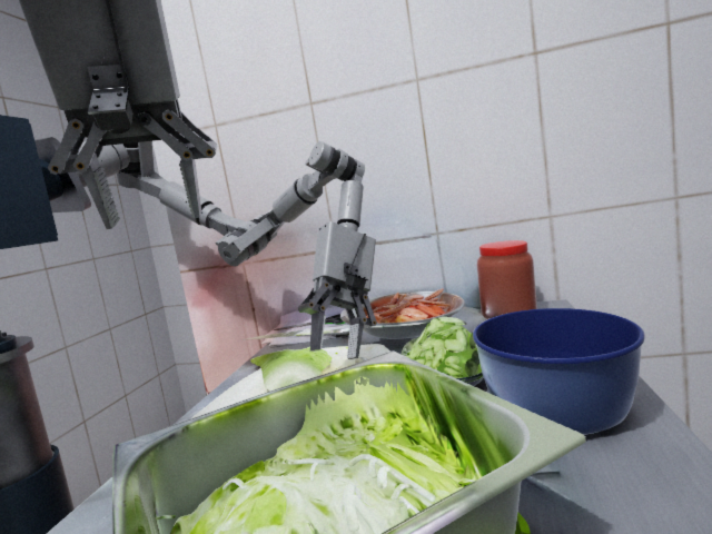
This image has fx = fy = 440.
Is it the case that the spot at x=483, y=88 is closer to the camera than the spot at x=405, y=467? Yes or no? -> no
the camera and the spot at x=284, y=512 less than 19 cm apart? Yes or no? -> no
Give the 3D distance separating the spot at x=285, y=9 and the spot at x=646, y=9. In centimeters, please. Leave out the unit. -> 76.7
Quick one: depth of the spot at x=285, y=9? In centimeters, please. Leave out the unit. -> 102.8
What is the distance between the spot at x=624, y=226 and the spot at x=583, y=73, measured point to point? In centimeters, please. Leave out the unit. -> 33.9
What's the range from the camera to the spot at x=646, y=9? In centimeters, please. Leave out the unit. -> 89.7
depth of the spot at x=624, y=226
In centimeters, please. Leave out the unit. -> 97.6
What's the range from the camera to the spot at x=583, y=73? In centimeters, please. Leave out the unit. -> 93.8
